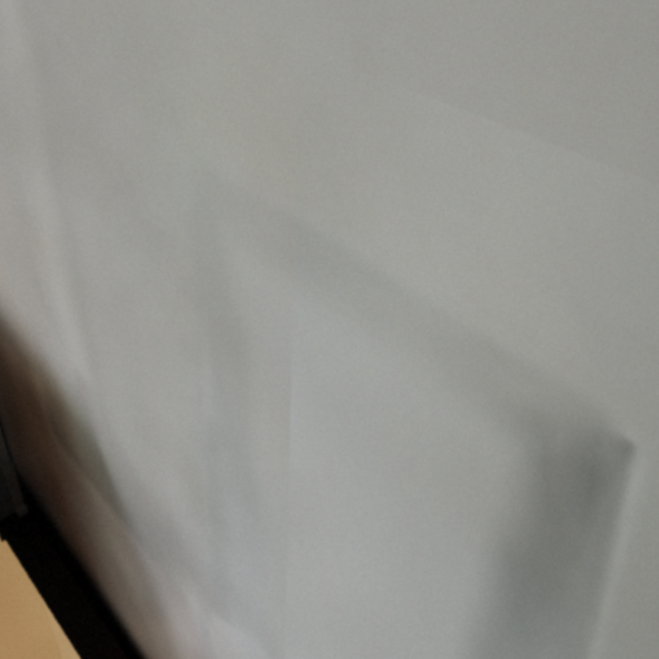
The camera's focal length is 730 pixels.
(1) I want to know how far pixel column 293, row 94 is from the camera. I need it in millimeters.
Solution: Approx. 428 millimeters.
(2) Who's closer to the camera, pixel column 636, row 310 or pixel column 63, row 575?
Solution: Pixel column 636, row 310.
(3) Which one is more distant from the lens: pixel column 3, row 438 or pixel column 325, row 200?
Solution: Pixel column 3, row 438.
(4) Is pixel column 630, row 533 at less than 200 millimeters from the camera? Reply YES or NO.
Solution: NO.
